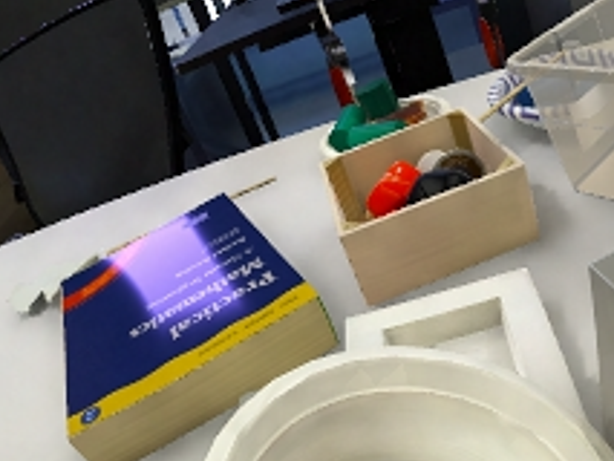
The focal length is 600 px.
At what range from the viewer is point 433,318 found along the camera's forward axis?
33.5cm

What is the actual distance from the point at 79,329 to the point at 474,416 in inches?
13.26

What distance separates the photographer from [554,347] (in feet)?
0.91

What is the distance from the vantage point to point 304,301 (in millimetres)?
371

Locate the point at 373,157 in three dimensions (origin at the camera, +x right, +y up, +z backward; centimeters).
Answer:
(5.5, 6.1, -49.6)

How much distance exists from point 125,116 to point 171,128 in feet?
0.43

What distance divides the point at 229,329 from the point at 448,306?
0.14m

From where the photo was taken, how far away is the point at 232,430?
0.646 ft

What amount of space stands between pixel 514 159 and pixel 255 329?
202mm

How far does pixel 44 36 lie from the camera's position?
100.8cm

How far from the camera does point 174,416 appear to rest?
36.2 cm

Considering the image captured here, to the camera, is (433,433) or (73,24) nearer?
(433,433)

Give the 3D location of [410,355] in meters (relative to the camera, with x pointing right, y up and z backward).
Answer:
(0.041, -0.050, -0.233)

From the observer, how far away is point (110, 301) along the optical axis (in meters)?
0.47

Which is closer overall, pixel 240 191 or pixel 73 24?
pixel 240 191

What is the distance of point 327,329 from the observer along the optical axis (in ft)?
1.26

